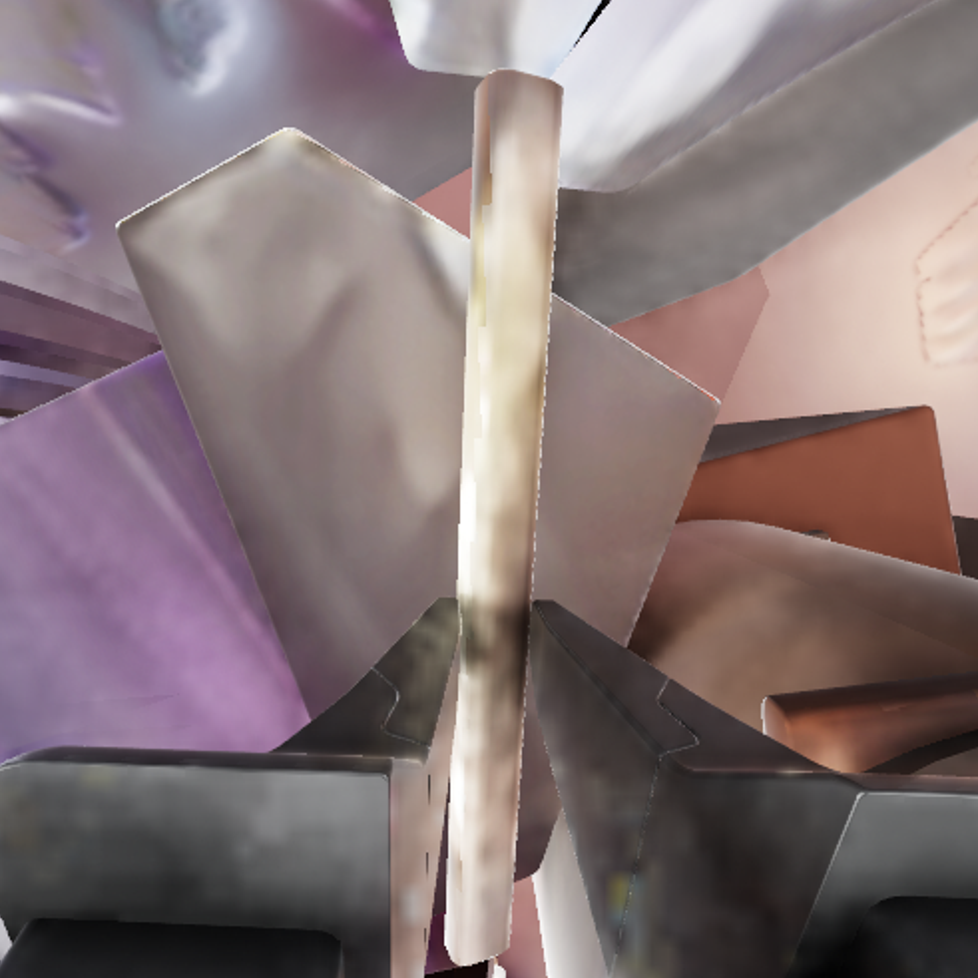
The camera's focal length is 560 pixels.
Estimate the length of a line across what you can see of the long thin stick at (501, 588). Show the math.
Real size ≈ 16.6 cm
Opposite edges: (488, 957), (520, 71)
Apparent size = √((520 - 488)² + (957 - 71)²) = 887 px
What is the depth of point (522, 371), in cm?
9.6
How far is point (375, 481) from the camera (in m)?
0.15
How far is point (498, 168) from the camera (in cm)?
8.8
